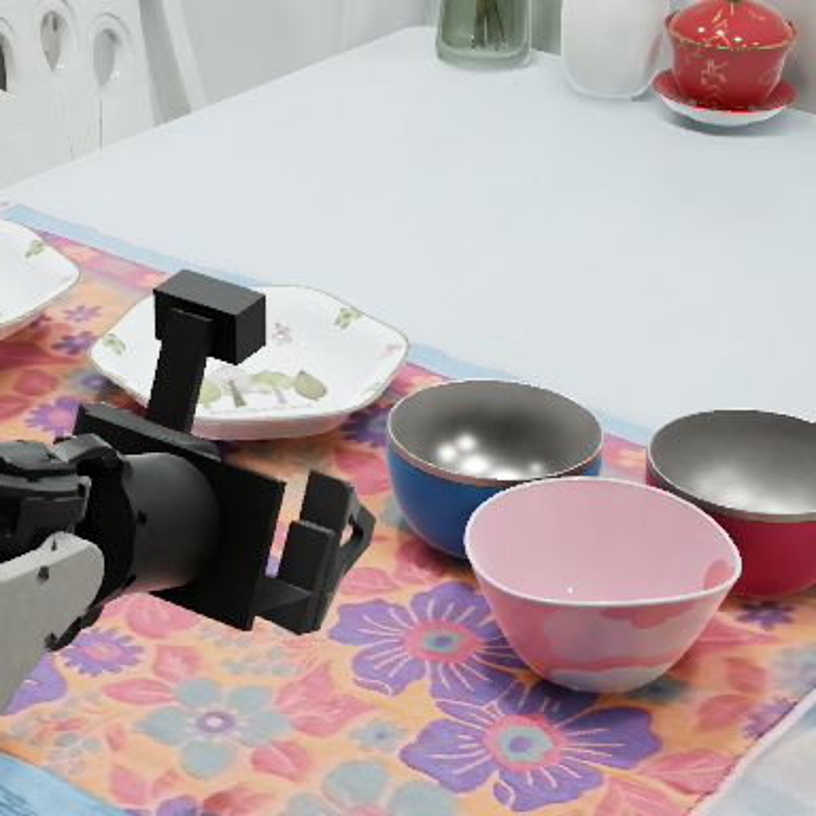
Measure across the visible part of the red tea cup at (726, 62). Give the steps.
Physical size ≈ 8.9 cm
Edge pixels: (671, 58), (781, 67)
Apparent size = sqrt((781 - 671)^2 + (67 - 58)^2) = 110 px
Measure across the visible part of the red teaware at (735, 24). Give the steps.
Physical size ≈ 9.5 cm
Edge pixels: (669, 24), (788, 24)
Apparent size = 788 - 669 = 119 px
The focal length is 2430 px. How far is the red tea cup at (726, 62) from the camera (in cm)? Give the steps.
Depth = focal length * physical size / apparent size = 2430 * 8.9 / 110 = 196.6 cm
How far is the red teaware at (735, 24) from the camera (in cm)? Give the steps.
Depth = focal length * physical size / apparent size = 2430 * 9.5 / 119 = 194.0 cm
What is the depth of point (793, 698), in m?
1.247
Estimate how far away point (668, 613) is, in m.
1.190
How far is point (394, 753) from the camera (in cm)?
119.6
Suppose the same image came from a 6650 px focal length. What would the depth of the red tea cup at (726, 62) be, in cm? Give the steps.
Depth = focal length * physical size / apparent size = 6650 * 8.9 / 110 = 538.0 cm
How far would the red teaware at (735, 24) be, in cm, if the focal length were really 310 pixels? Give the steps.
Depth = focal length * physical size / apparent size = 310 * 9.5 / 119 = 24.7 cm
